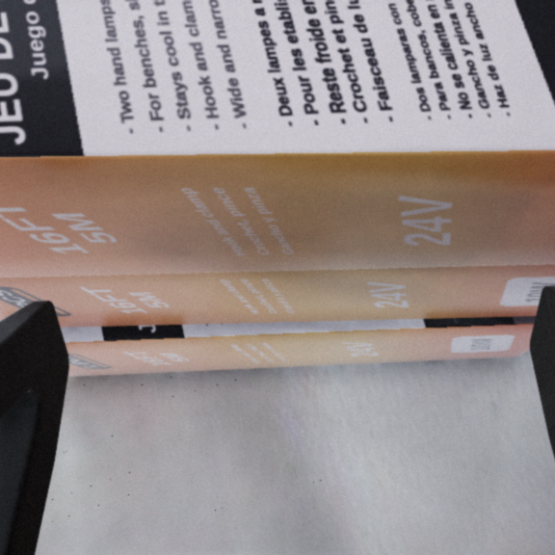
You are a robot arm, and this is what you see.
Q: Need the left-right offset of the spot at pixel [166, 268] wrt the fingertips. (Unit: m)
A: 0.028 metres to the left
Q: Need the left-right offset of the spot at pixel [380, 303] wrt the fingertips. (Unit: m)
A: 0.020 metres to the right
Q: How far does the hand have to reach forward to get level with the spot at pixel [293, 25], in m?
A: 0.016 metres
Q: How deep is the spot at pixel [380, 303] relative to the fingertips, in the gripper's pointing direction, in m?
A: 0.052 metres
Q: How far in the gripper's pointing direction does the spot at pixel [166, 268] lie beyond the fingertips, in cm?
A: 2.8 centimetres
